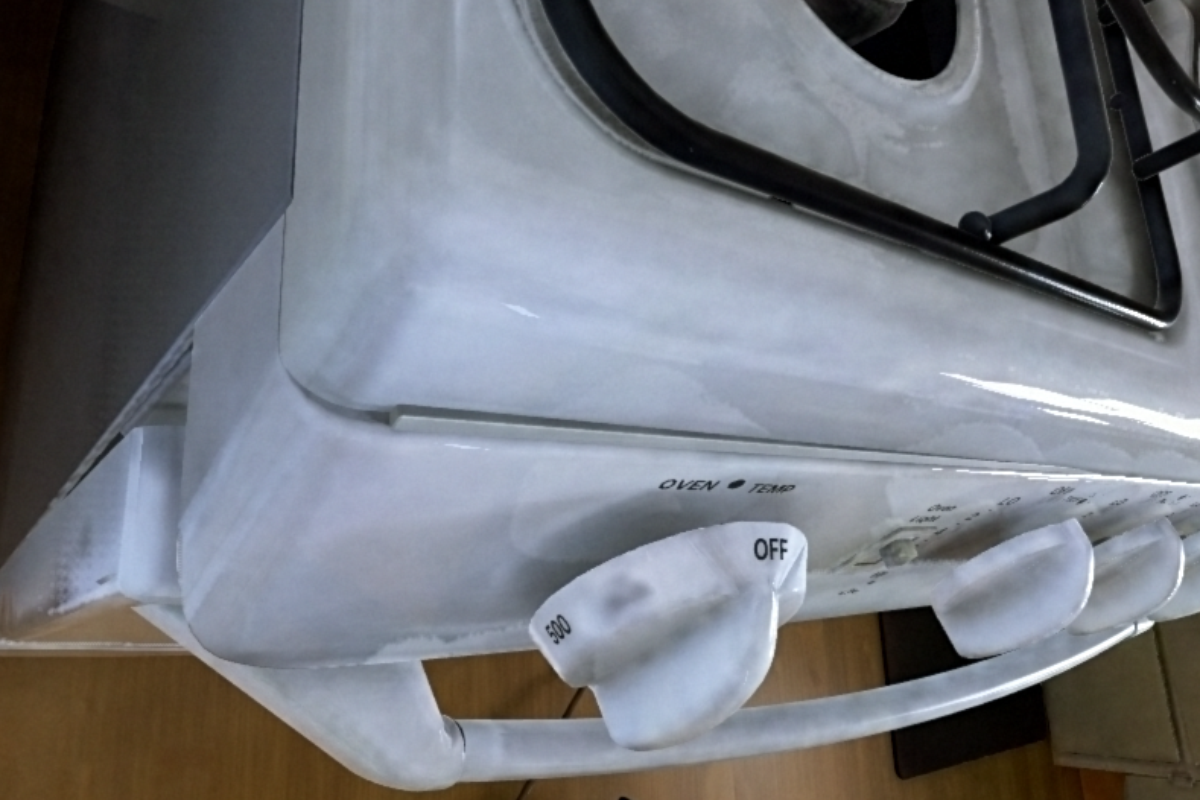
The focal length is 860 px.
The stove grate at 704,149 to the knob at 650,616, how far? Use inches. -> 3.3
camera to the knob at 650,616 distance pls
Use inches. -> 6.2
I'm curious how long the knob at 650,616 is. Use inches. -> 2.2
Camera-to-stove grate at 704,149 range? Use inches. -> 5.2
